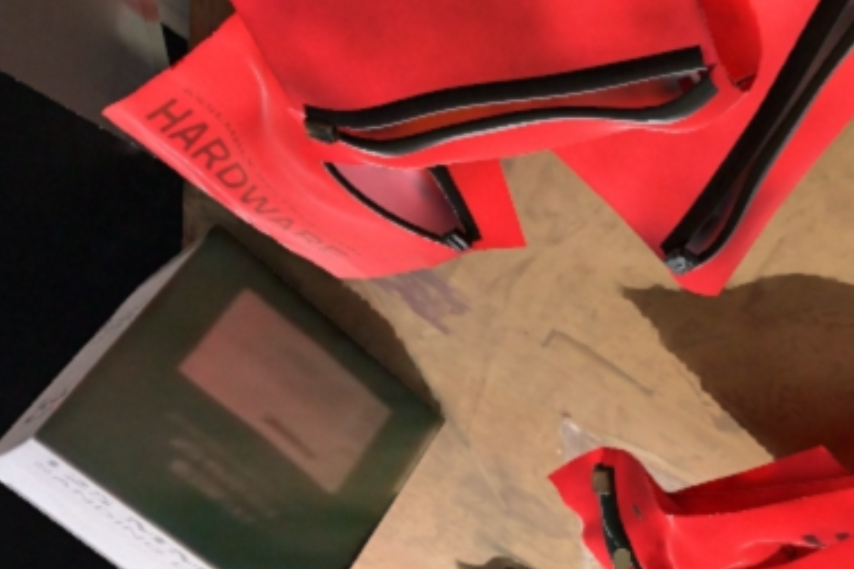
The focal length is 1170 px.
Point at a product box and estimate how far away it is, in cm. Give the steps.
Pixel: (227, 477)
Opposite edges: (92, 338), (354, 562)
Apparent size = √((354 − 92)² + (562 − 338)²) = 345 px
Real size ≈ 17.2 cm
Distance = focal length × real size ÷ apparent size = 1170 × 17.2 ÷ 345 = 58.3 cm
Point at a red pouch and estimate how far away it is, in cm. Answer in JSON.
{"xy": [735, 543], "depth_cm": 38.0}
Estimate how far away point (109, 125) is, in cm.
153.7
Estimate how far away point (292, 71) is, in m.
0.295
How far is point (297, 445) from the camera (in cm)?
57.1
